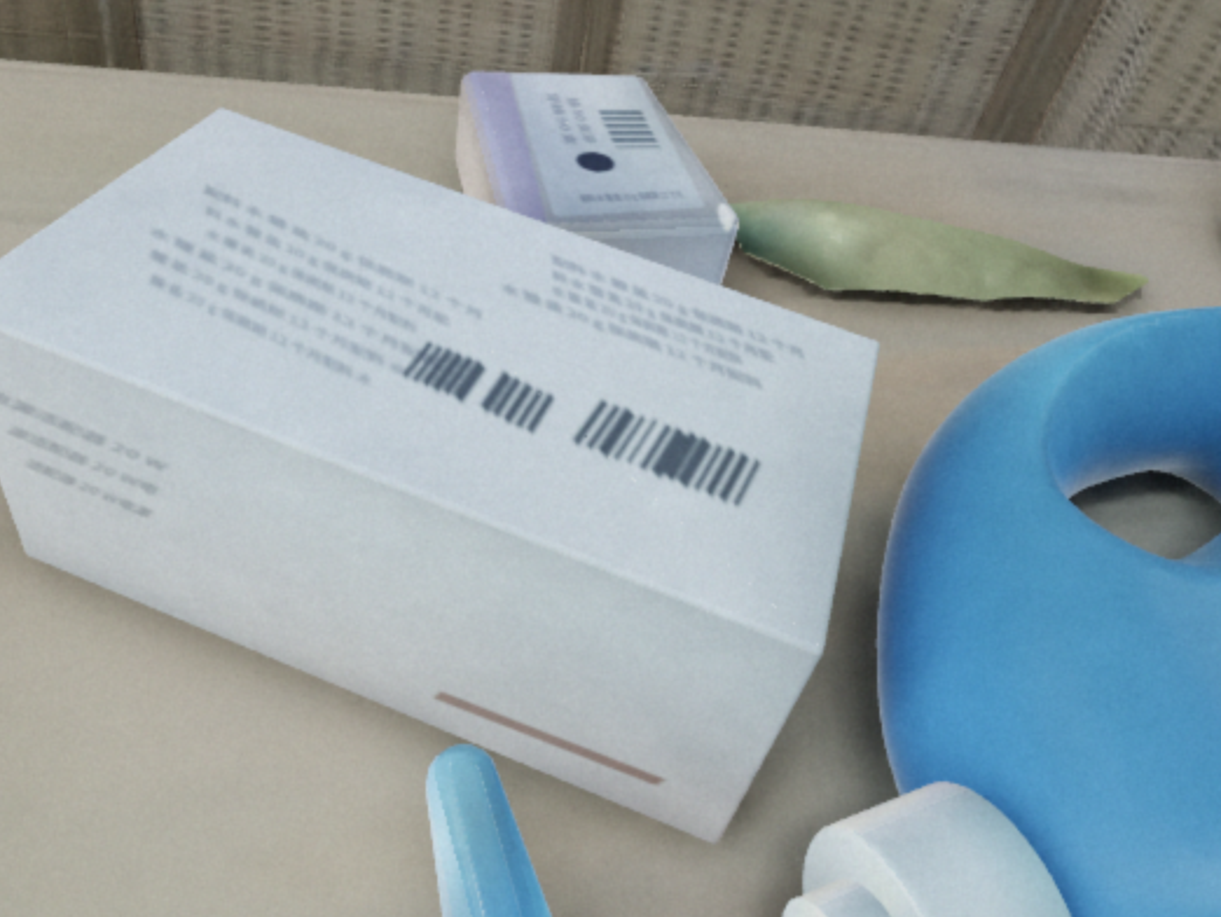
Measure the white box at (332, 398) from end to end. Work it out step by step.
Real size ≈ 12.4 cm
Opposite edges: (0, 259), (831, 607)
Size in the image = √((831 − 0)² + (607 − 259)²) = 901 px
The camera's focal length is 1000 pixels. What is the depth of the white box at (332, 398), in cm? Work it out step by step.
Depth = focal length × real size ÷ size in the image = 1000 × 12.4 ÷ 901 = 13.8 cm
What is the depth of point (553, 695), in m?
0.144
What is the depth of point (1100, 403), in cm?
18.4
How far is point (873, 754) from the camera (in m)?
0.174
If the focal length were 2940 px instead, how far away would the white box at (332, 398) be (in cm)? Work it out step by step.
Depth = focal length × real size ÷ size in the image = 2940 × 12.4 ÷ 901 = 40.5 cm
